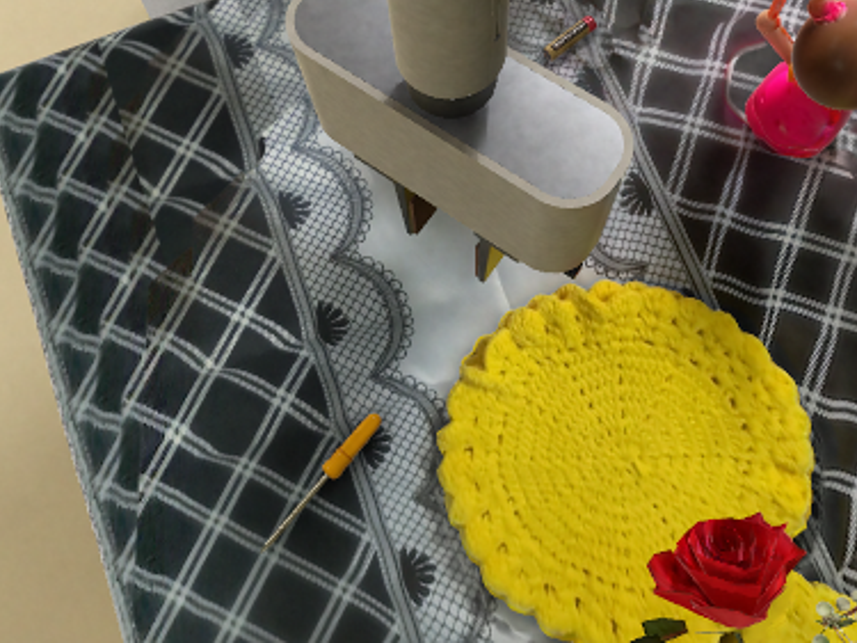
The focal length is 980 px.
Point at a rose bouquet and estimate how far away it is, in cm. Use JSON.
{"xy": [727, 552], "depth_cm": 57.4}
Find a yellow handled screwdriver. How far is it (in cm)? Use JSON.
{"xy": [366, 433], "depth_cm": 76.8}
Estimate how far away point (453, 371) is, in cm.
78.6
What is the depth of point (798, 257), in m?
0.784
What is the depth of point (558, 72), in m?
0.834
